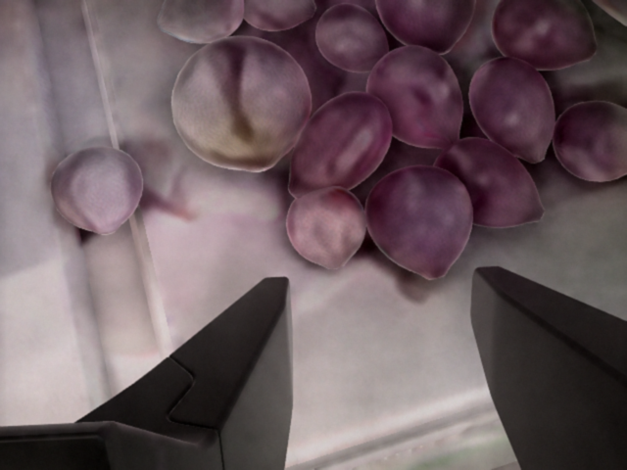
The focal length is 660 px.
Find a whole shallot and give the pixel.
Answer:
(334,216)

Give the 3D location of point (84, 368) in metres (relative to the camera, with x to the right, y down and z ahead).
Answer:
(-0.055, 0.032, 0.161)

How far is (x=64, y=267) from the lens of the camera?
169 millimetres

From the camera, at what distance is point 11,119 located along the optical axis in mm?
184

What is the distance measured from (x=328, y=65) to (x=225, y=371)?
13.6cm

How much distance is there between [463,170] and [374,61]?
1.61 inches

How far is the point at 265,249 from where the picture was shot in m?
0.171

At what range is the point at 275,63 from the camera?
157 millimetres

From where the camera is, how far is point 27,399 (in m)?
0.157

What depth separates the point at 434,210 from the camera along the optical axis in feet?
0.503

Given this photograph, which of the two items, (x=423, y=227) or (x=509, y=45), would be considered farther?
(x=509, y=45)

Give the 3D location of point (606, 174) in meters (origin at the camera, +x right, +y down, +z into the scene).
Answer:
(0.075, -0.015, 0.170)

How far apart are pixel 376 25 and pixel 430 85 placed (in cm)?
2.7

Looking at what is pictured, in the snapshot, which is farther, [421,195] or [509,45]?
[509,45]

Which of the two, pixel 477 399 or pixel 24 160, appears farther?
pixel 24 160

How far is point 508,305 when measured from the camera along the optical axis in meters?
0.091

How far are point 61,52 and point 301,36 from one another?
0.237 feet

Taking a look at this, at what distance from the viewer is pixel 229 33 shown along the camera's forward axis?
0.187 m
